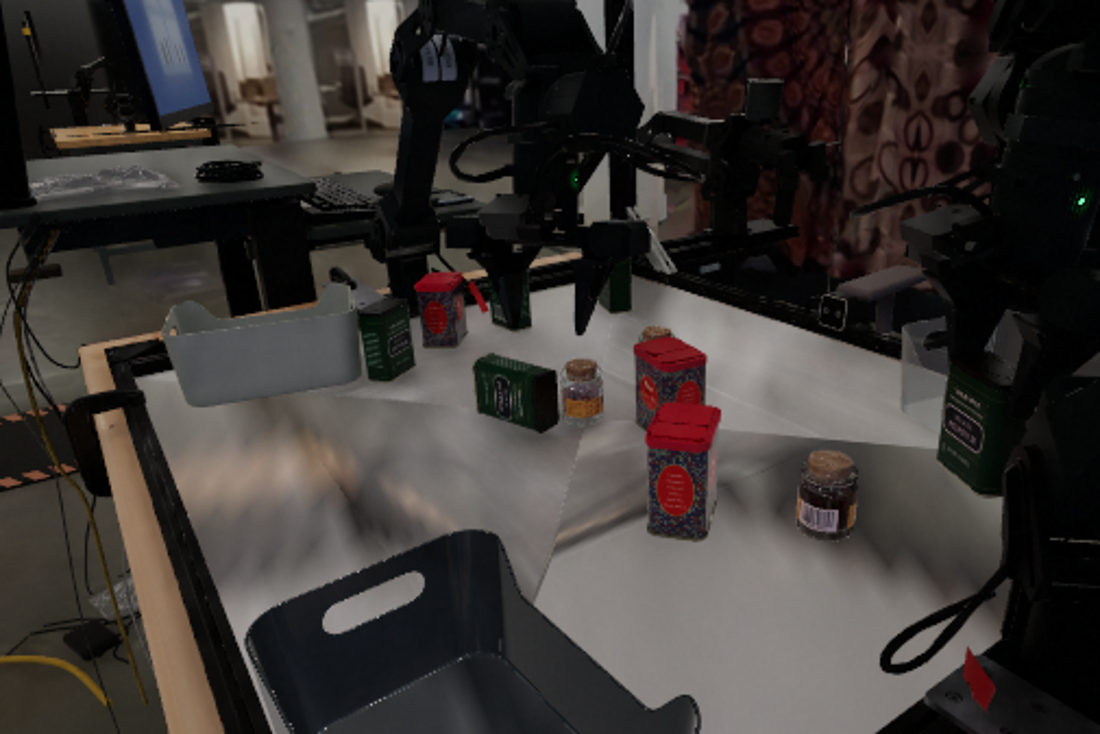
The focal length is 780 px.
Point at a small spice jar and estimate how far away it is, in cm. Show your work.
Position in the image: (839, 491)
Opposite edges: (824, 541), (830, 451)
Apparent span = sqrt((830 - 824)^2 + (541 - 451)^2) = 90 px
Actual span ≈ 6.5 cm
Distance from the camera = focal length * actual span / apparent span = 780 * 6.5 / 90 = 56.3 cm
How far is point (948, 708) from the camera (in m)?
0.390
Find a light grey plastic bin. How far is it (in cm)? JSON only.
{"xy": [306, 338], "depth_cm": 82.7}
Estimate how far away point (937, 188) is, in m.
0.422
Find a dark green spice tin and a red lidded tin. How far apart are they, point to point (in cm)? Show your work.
Dark green spice tin: pixel (504, 384), depth ≈ 73.8 cm
Red lidded tin: pixel (695, 430), depth ≈ 55.3 cm
Offset in the image plane ≈ 16.1 cm
Depth offset = 73.8 - 55.3 = 18.5 cm
Total distance = sqrt(offset in the image plane^2 + depth offset^2) = sqrt(16.1^2 + 18.5^2) = 24.5 cm
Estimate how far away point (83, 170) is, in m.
1.538
